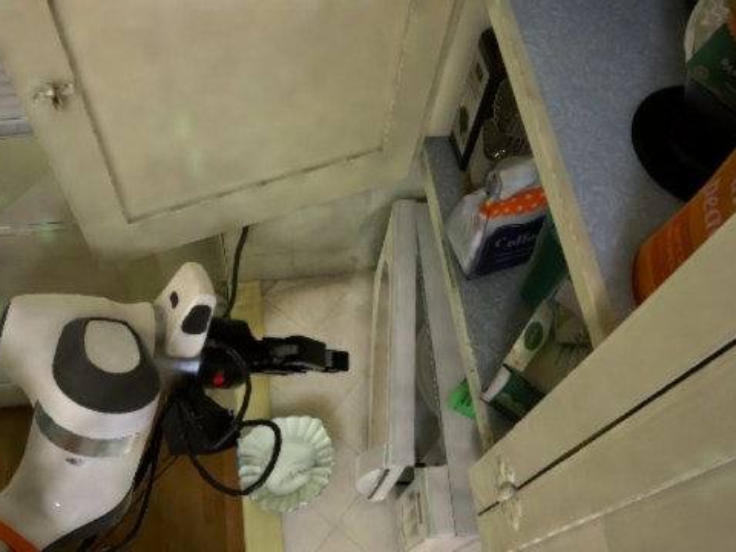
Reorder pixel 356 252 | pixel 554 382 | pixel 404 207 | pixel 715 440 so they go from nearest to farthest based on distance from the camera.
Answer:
pixel 715 440 < pixel 554 382 < pixel 404 207 < pixel 356 252

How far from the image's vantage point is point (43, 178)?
42.79 inches

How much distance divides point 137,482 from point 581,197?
1.720 feet

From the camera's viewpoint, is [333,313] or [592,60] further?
[333,313]

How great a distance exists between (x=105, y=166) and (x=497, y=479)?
1.541 ft

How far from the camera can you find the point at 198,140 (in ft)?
2.284

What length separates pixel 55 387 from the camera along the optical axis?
1.736 ft

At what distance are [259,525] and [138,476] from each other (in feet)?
1.095

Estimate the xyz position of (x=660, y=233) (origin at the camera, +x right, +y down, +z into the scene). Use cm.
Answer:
(19.3, -2.8, 48.0)

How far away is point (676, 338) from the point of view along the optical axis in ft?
1.178

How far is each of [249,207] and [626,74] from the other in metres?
0.432

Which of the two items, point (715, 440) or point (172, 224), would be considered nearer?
point (715, 440)

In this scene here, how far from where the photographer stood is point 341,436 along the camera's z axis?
108.9cm

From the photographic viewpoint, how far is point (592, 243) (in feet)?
1.660

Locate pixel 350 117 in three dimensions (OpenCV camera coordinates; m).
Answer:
(-0.020, -0.174, 0.769)

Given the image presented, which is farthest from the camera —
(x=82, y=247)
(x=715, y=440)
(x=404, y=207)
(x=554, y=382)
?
(x=82, y=247)

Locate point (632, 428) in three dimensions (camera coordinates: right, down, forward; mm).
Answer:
(150, 87, 409)

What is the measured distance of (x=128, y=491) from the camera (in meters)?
0.607

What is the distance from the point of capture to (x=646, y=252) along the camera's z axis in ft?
1.602

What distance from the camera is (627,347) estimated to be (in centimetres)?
40.6

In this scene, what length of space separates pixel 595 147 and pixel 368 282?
0.702m

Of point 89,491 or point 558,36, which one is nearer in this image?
point 89,491

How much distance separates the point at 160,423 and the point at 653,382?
53.2cm
